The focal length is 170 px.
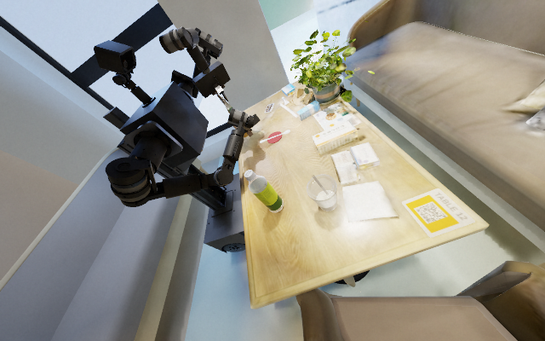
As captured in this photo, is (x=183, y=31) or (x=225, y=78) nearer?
(x=183, y=31)

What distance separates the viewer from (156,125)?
63.1 centimetres

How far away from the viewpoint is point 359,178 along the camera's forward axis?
591 millimetres

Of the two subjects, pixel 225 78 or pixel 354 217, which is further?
pixel 225 78

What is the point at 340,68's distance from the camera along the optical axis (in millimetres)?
732

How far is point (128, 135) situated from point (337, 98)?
0.942 meters

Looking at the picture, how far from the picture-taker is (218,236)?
3.915ft

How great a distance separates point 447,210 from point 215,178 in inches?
28.43

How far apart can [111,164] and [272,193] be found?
0.471 m

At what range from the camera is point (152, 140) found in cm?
64.2

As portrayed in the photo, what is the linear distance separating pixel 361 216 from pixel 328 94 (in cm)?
62.6

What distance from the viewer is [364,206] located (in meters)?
0.528

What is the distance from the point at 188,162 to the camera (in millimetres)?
927

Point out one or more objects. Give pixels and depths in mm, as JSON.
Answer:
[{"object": "small light blue carton", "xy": [304, 115], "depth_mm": 907}, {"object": "plastic bottle", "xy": [276, 203], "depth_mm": 614}, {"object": "green potted plant", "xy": [323, 79], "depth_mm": 748}, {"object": "white napkin", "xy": [359, 209], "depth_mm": 529}, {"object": "white box", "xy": [330, 135], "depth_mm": 700}, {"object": "flat yellow-white rectangle", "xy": [442, 210], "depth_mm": 446}]

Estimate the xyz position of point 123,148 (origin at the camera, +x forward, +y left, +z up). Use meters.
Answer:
(0.851, 0.730, 0.106)

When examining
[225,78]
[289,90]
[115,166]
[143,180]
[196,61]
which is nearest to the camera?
[115,166]

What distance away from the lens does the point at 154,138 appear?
0.651m

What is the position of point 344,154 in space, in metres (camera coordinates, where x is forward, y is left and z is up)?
(0.674, -0.278, 0.061)
